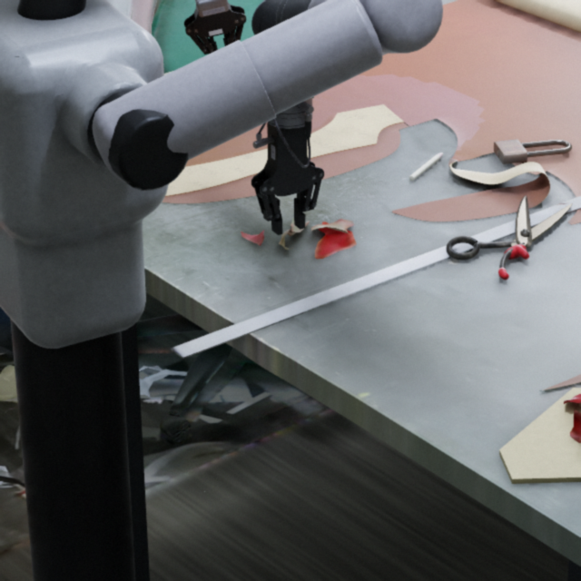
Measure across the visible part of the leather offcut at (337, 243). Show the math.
Physical span: about 5.1 cm
Edge pixels: (317, 243), (356, 243)
Span in pixels = 356 - 317 = 39 px
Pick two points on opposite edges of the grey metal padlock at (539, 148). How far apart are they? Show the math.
Physical span: about 10.7 cm
Edge pixels: (494, 153), (571, 145)
Span in pixels = sqrt((571 - 494)^2 + (153 - 145)^2) = 77 px
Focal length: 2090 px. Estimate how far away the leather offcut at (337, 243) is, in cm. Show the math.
Distance = focal length * physical span / span in pixels = 2090 * 5.1 / 39 = 273.3 cm
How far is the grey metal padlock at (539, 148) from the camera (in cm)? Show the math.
Distance = focal length * physical span / span in pixels = 2090 * 10.7 / 77 = 290.4 cm
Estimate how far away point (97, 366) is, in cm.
246.2
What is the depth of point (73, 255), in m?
2.347
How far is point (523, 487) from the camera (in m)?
2.168
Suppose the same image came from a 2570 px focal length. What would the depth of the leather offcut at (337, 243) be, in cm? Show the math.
Distance = focal length * physical span / span in pixels = 2570 * 5.1 / 39 = 336.1 cm
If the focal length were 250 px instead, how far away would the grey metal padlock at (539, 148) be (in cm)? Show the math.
Distance = focal length * physical span / span in pixels = 250 * 10.7 / 77 = 34.7 cm
